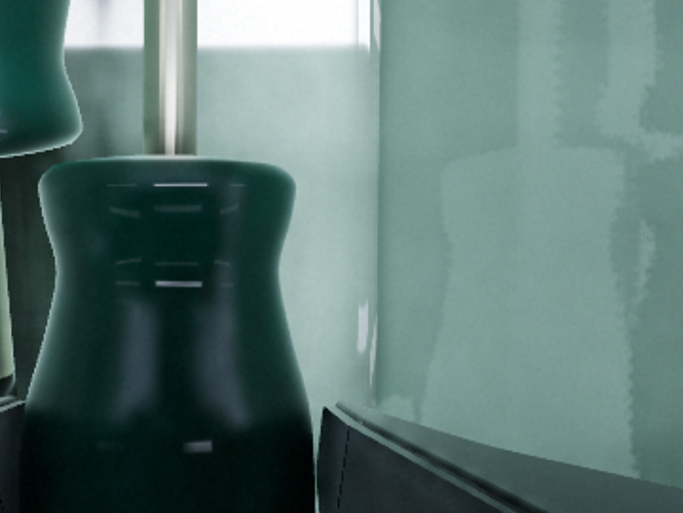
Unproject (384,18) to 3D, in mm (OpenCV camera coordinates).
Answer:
(6, -37, 130)

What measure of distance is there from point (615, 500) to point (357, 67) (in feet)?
0.34

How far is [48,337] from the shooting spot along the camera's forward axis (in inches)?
3.23

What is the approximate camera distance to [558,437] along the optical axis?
0.10 m

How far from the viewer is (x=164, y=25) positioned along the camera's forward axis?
0.09 m

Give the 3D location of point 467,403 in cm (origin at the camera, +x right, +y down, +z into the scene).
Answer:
(1.6, 1.9, 11.4)

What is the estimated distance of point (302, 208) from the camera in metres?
0.14

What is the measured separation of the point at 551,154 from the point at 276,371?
0.126 ft

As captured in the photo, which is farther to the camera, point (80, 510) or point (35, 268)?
point (35, 268)

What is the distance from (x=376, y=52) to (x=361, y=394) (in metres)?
0.06

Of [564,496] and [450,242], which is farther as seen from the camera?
[450,242]

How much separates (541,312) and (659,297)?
18 millimetres

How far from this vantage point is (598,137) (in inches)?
3.43

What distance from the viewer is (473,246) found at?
110 mm

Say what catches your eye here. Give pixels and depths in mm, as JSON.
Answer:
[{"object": "dark green stubby screwdriver", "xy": [207, 437], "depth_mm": 77}]

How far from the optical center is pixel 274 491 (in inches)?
3.15

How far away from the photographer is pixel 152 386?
0.08 m
